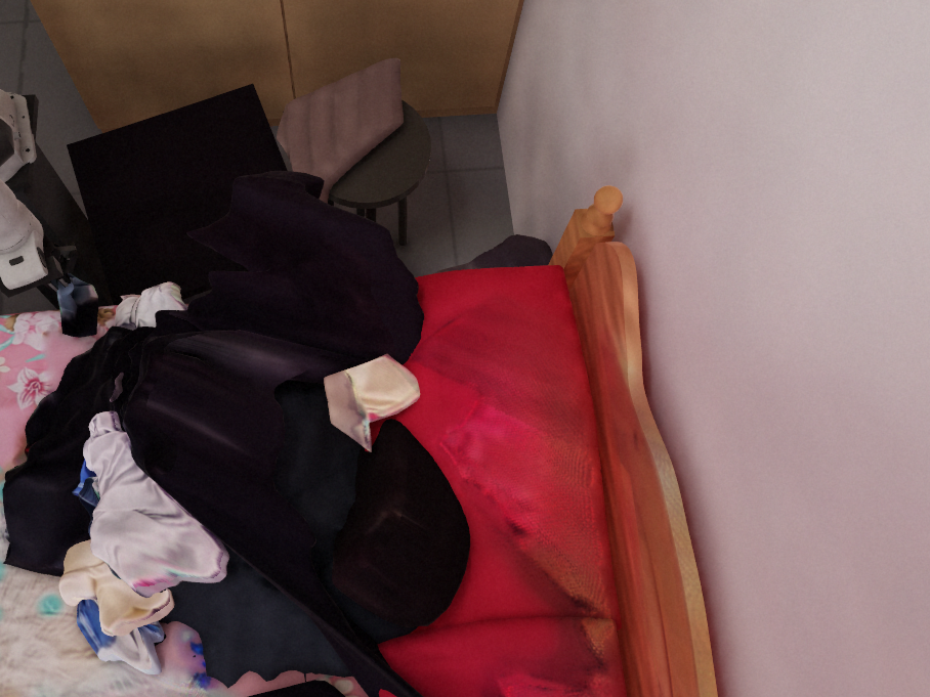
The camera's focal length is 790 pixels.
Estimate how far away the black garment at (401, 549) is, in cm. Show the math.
Physical span ≈ 26.3 cm
Edge pixels: (382, 619), (429, 452)
Span in the image = √((429 − 382)² + (619 − 452)²) = 173 px
Depth = focal length × physical span / span in the image = 790 × 26.3 / 173 = 120.1 cm
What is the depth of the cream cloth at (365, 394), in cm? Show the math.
Physical span ≈ 14.8 cm
Edge pixels: (336, 427), (396, 360)
Span in the image = √((396 − 336)² + (427 − 360)²) = 90 px
Depth = focal length × physical span / span in the image = 790 × 14.8 / 90 = 129.9 cm
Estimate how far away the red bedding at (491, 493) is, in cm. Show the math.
Physical span ≈ 56.0 cm
Edge pixels: (463, 269), (507, 618)
Span in the image = √((507 − 463)² + (618 − 269)²) = 352 px
Depth = focal length × physical span / span in the image = 790 × 56.0 / 352 = 125.7 cm
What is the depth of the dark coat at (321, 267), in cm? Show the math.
Physical span ≈ 39.5 cm
Edge pixels: (190, 237), (417, 289)
Span in the image = √((417 − 190)² + (289 − 237)²) = 233 px
Depth = focal length × physical span / span in the image = 790 × 39.5 / 233 = 133.9 cm
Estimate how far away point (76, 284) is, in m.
1.432
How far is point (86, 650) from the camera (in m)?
1.266
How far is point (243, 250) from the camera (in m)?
1.317
